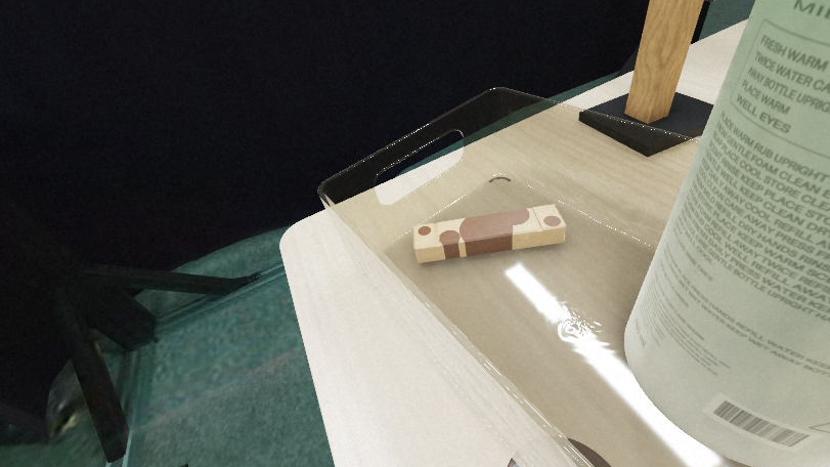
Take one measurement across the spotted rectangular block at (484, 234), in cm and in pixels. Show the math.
Actual size ≈ 9.6 cm
Opposite edges: (413, 245), (564, 222)
Size in the image = sqrt((564 - 413)^2 + (245 - 222)^2) = 153 px
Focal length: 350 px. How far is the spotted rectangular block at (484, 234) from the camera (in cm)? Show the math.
Depth = focal length * actual size / size in the image = 350 * 9.6 / 153 = 22.0 cm
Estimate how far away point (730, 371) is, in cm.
11.0
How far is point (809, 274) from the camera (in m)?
0.080
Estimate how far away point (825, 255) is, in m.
0.076
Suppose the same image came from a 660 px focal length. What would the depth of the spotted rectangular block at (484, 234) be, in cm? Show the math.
Depth = focal length * actual size / size in the image = 660 * 9.6 / 153 = 41.4 cm
